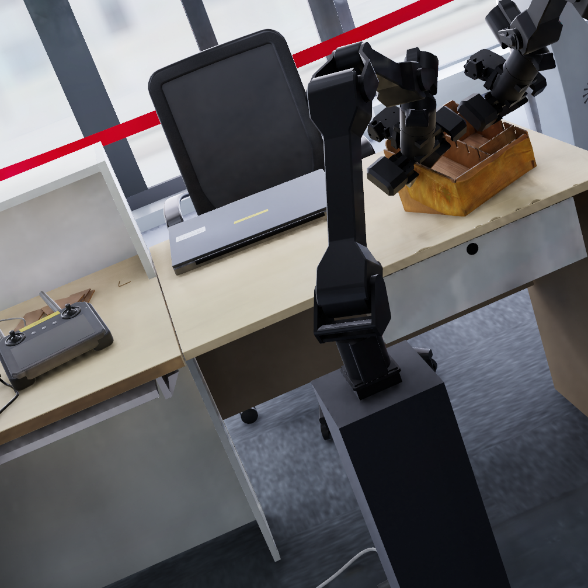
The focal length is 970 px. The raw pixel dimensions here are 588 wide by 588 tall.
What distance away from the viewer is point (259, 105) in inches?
109.37

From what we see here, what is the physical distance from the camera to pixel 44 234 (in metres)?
2.023

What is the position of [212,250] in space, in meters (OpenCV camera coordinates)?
(-0.156, -0.083, 1.863)

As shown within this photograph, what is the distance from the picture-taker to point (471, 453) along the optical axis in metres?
2.315

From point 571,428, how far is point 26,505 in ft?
4.188

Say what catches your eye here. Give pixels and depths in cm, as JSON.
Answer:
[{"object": "black electronic gadget", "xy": [32, 346], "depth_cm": 166.8}, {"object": "dark gray laptop", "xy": [285, 203], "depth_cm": 196.1}, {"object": "drawer", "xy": [435, 300], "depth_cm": 162.1}]

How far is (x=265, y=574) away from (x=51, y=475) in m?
0.536

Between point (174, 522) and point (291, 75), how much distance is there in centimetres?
127.4

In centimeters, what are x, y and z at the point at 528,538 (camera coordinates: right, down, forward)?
(48.2, 50.2, 199.2)

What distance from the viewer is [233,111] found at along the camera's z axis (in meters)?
2.779

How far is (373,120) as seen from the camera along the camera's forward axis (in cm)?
161.8

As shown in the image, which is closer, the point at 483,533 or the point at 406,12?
the point at 483,533

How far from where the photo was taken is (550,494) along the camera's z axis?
6.856 feet

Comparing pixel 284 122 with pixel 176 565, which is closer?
pixel 176 565

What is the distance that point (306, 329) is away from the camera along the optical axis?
2.166 m

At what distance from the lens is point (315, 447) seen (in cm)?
257.1

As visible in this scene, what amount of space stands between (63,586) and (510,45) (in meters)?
1.599
